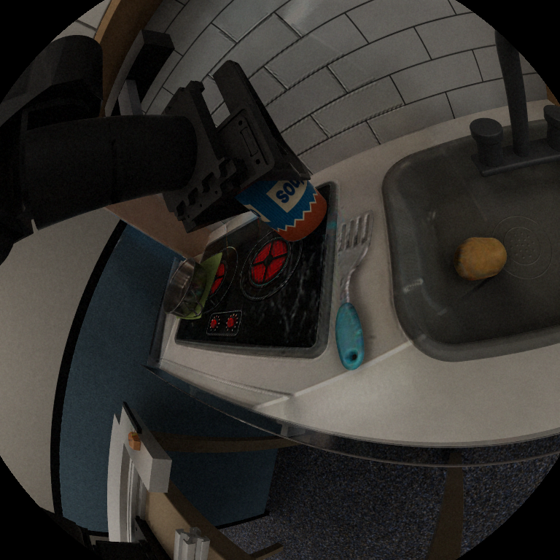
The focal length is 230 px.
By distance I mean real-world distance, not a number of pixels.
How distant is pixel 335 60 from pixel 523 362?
27.4cm

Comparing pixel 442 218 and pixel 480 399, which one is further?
pixel 442 218

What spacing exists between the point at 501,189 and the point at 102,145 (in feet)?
1.053

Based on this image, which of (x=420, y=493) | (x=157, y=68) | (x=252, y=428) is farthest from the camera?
(x=252, y=428)

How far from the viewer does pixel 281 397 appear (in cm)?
16.5

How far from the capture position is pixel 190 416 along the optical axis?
462 mm

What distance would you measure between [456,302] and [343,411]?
12.6 cm

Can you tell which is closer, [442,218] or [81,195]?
[81,195]

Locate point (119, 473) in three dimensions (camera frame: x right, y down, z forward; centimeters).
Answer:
(-22.2, 26.8, 17.6)

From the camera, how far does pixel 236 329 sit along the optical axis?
0.773 feet

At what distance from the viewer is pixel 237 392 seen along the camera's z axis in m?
0.198

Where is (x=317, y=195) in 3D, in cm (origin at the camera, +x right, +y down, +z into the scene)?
(3.7, -8.4, 21.2)

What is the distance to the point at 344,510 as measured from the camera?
0.408 metres

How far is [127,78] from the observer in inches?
3.65

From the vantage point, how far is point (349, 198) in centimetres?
21.3

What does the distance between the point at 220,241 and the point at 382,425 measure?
34.9 cm

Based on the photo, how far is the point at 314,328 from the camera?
0.170 meters
